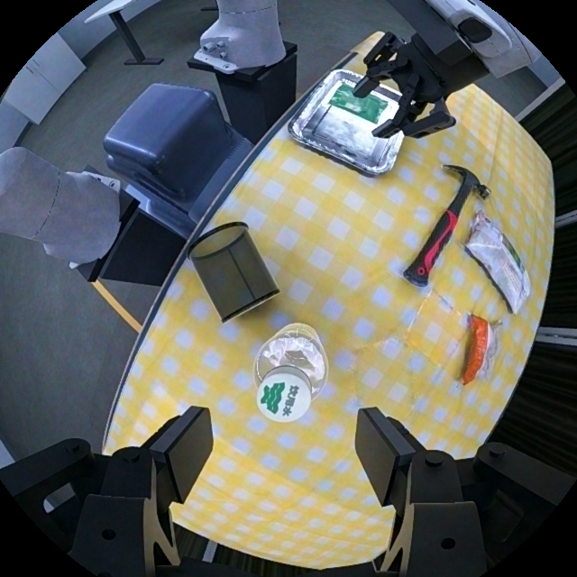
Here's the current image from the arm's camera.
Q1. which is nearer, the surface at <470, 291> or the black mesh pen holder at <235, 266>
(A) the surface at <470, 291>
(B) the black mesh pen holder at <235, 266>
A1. (B)

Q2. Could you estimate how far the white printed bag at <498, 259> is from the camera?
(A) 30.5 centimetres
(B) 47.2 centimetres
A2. (A)

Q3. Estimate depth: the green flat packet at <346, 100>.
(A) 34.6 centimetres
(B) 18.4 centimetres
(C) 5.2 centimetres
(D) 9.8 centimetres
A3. (A)

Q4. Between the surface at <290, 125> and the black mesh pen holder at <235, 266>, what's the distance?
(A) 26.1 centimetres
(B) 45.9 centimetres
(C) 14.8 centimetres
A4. (A)

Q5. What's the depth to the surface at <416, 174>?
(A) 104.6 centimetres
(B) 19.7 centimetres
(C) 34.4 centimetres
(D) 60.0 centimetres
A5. (C)

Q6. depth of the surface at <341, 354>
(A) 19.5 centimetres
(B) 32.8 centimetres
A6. (B)

